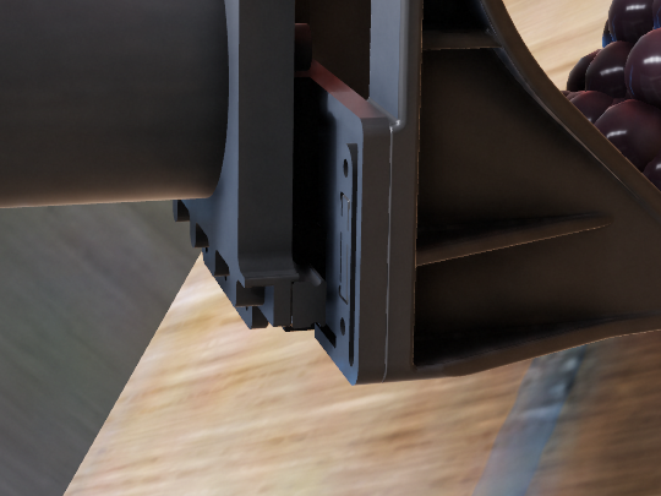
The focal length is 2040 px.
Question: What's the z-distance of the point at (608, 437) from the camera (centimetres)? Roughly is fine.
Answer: about 45 centimeters

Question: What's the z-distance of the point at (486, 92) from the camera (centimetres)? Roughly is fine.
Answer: about 38 centimeters

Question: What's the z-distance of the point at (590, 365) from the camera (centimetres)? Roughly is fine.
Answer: about 47 centimeters

